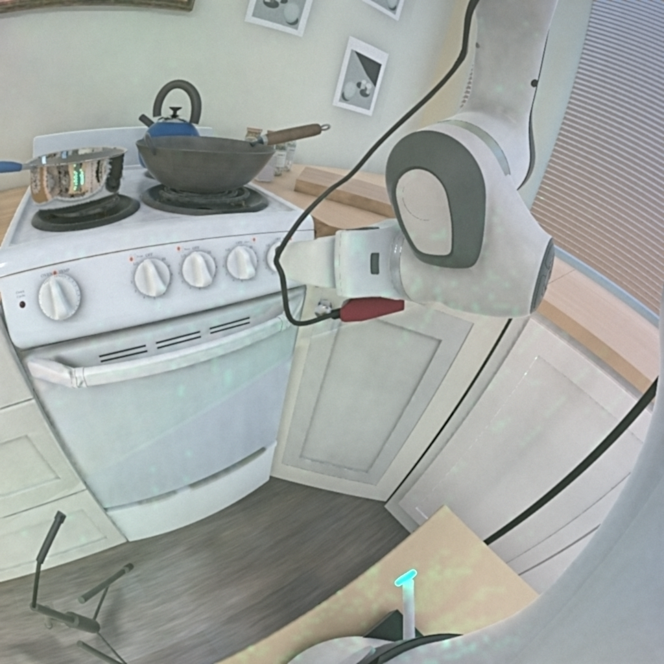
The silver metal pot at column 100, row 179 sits 36.5 cm from the camera.
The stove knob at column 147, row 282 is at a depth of 39.7 cm.
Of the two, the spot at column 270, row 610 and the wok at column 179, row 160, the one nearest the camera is the wok at column 179, row 160.
